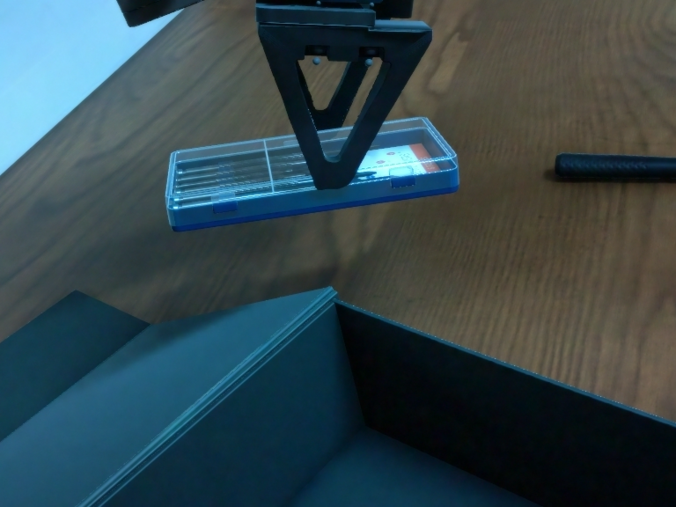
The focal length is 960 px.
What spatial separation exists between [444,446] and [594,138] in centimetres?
31.5

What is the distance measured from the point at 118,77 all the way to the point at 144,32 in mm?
86

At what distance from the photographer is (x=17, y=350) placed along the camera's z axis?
1.877 ft

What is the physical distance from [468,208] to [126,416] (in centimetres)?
28.9

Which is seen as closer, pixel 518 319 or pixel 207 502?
pixel 207 502

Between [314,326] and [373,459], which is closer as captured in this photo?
[314,326]

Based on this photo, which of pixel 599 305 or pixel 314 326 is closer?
pixel 314 326

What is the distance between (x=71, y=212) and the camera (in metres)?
0.716

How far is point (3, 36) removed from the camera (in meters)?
0.793

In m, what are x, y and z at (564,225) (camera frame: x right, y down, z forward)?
(0.138, -0.017, 0.587)

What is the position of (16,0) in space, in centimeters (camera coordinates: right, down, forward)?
(-27.5, -21.6, 80.8)

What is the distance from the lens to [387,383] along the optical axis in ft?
1.425

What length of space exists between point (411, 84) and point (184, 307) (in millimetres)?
312

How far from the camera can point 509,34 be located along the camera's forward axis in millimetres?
843

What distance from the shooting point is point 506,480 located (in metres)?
0.416

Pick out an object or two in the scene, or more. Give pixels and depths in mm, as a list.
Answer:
- black hammer (601, 165): 614 mm

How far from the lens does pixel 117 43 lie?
949 mm

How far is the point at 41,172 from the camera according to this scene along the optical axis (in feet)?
2.569
